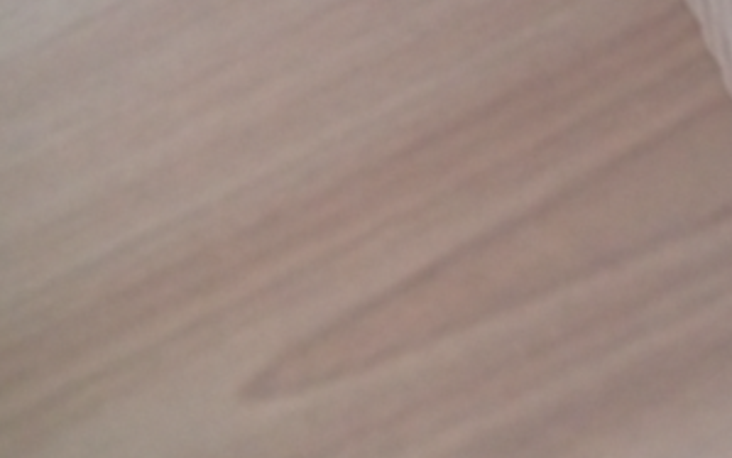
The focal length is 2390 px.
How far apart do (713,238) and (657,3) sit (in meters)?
0.030

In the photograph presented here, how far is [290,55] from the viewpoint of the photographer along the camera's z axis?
0.280 m

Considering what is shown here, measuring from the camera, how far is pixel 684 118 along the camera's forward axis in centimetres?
27.1

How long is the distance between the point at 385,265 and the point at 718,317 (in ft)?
0.124

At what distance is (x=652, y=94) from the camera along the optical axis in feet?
0.893

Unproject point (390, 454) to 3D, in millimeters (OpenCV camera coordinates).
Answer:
(3, 25, 263)

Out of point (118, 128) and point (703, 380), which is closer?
point (703, 380)

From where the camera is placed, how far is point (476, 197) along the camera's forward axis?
0.890 feet

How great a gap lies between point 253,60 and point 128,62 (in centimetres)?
1.5

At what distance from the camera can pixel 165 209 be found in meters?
0.276

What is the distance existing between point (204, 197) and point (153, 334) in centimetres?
1.7

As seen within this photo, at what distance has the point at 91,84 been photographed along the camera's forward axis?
283 mm

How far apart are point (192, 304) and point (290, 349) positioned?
13 mm

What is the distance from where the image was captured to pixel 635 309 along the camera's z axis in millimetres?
264

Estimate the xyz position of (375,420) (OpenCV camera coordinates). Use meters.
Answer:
(0.001, 0.021, 0.265)

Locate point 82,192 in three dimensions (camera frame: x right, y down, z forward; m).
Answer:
(-0.033, -0.004, 0.279)

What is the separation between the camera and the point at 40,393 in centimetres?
27.1

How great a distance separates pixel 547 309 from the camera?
266 millimetres
